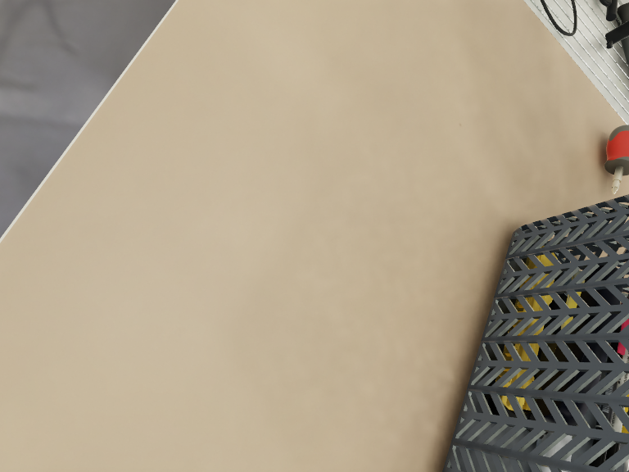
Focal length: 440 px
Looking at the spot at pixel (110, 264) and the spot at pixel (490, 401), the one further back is the spot at pixel (490, 401).
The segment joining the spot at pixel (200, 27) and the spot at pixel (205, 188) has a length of 8.6cm.
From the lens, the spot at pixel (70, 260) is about 18.6cm away.
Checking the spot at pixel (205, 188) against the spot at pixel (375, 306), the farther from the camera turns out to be the spot at pixel (375, 306).
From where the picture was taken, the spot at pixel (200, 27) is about 23.3cm away.
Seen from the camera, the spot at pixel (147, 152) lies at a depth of 20.9cm.
